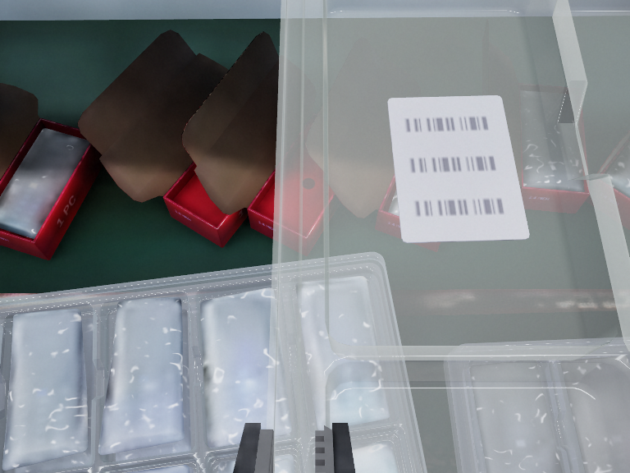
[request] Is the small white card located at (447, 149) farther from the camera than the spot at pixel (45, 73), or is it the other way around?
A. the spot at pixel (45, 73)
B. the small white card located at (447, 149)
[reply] A. the spot at pixel (45, 73)
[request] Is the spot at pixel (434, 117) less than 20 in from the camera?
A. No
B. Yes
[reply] B. Yes
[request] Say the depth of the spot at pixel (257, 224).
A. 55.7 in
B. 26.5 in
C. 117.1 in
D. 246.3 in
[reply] B. 26.5 in
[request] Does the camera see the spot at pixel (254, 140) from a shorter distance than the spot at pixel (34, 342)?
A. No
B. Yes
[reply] A. No
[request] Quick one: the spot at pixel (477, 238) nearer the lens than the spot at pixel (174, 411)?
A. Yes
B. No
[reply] A. Yes
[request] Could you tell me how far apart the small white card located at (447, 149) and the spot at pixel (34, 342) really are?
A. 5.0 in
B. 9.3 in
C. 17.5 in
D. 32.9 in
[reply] C. 17.5 in
